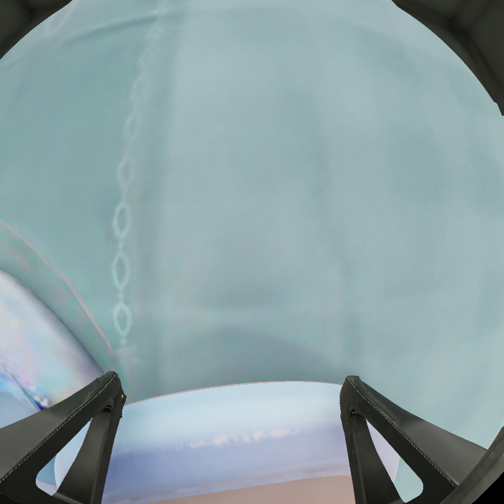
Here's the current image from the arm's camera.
**Give the horizontal offset in the image from the fingertips to pixel 62,353. Roughly is fine. Reply in plain English.**
Estimate: 0.10 m to the left.

**Report fingertip-to-pixel 66,350 range. Roughly is fine. Reply in plain English.**
Around 0.10 m, I'd say.

**Looking at the image, is pixel 285,388 situated on the gripper's left or right? Reply in plain English.**
I'd say right.

**Report the depth value at pixel 62,353. Roughly is fine. Reply in plain English.**
0.11 m.

